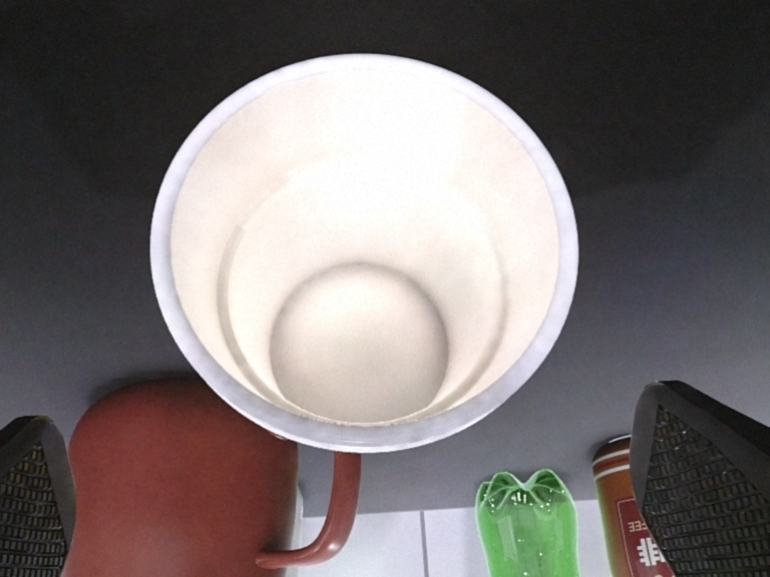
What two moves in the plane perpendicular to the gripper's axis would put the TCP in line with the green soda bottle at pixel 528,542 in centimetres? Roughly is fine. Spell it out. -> Ten centimetres to the right, twenty-four centimetres down.
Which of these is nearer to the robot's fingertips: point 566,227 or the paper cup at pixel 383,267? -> Point 566,227.
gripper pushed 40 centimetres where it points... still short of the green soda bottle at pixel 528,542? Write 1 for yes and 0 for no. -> 0
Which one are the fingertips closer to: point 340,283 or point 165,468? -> Point 340,283.
